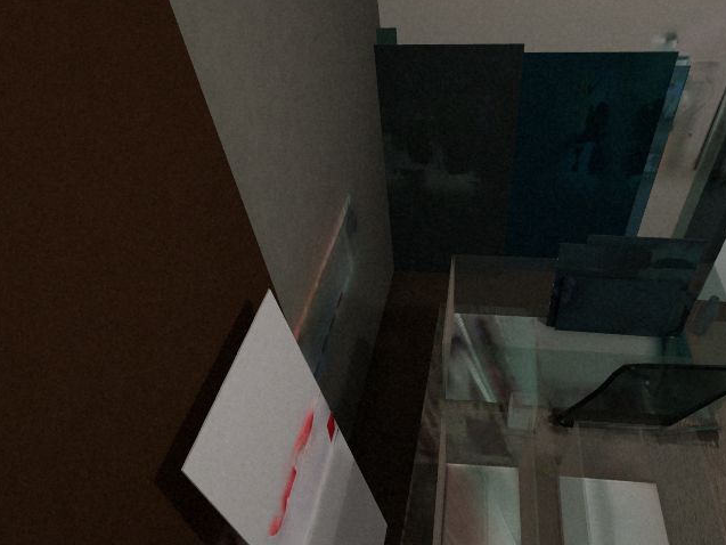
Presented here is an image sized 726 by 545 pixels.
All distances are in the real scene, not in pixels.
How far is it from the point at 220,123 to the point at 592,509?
1138 millimetres

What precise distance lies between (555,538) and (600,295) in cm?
65.5

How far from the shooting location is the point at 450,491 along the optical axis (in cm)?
111.0

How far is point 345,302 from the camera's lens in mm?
1979

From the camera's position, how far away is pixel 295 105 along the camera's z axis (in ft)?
4.724

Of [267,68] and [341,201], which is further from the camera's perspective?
[341,201]

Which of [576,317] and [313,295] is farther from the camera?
[313,295]

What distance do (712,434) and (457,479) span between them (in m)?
0.644

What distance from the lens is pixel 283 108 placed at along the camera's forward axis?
1.362 m

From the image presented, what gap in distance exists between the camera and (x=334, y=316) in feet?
6.047

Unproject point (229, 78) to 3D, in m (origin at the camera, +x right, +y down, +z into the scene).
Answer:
(-0.262, -0.383, 1.105)

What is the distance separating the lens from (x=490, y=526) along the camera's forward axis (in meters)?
1.037

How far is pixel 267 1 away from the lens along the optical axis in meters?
1.262

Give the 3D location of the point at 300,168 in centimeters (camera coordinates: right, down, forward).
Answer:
(-16.8, -28.2, 148.4)

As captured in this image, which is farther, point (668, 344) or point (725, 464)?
point (668, 344)

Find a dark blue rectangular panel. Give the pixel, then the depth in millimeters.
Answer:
(617, 267), 1282 millimeters

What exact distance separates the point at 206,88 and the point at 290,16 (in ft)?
1.584

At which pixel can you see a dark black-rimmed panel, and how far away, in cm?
(642, 392), 109.4 cm

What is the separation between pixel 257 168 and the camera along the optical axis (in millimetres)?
1229
